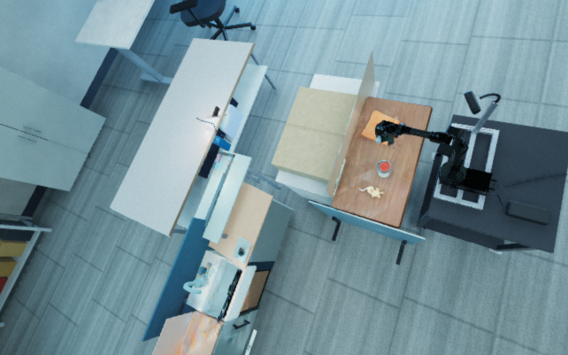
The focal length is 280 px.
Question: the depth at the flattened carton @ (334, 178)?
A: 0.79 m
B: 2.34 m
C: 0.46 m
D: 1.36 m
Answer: D: 1.36 m

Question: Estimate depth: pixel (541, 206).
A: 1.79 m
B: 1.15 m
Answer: B: 1.15 m

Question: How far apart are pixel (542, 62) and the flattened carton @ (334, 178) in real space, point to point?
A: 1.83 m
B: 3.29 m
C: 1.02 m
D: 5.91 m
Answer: A: 1.83 m

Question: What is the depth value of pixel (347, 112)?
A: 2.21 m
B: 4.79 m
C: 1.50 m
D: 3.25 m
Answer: C: 1.50 m

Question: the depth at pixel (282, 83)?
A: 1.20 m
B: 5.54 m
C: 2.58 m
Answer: C: 2.58 m

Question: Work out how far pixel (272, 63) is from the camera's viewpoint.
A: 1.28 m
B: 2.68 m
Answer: B: 2.68 m

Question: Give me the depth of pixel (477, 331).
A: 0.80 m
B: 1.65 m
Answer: B: 1.65 m

